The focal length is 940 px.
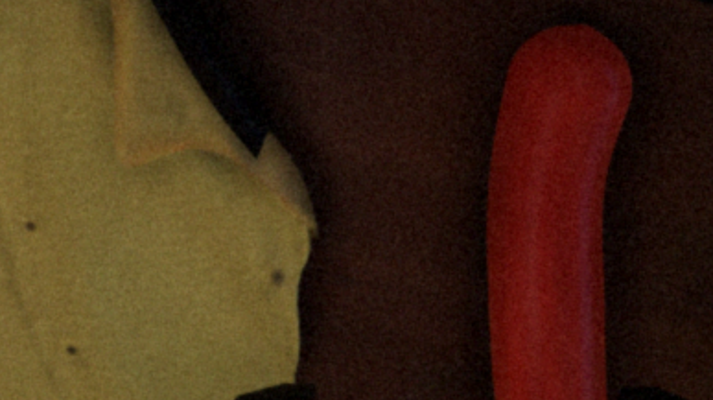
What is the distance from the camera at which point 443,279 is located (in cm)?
21.5

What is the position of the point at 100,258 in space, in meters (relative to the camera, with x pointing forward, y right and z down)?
(0.219, -0.056, 0.013)

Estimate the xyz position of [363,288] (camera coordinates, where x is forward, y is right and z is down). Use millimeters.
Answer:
(218, 2, 20)

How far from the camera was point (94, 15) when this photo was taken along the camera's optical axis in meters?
0.200

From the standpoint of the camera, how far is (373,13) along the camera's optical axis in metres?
0.197

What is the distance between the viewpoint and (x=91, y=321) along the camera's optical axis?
22.5cm

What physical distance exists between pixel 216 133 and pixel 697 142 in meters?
0.101

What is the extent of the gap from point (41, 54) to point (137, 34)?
0.100 feet

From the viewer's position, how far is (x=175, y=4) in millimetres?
187

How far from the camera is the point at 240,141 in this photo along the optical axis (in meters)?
0.194

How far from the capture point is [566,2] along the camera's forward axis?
0.626ft

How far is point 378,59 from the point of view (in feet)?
0.655

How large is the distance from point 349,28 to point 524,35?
3.7 cm

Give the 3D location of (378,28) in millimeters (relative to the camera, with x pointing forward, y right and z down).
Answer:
(197, 5, -36)

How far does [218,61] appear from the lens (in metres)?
0.192

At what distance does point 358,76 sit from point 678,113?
0.069 m

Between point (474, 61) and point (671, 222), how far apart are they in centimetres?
5.7
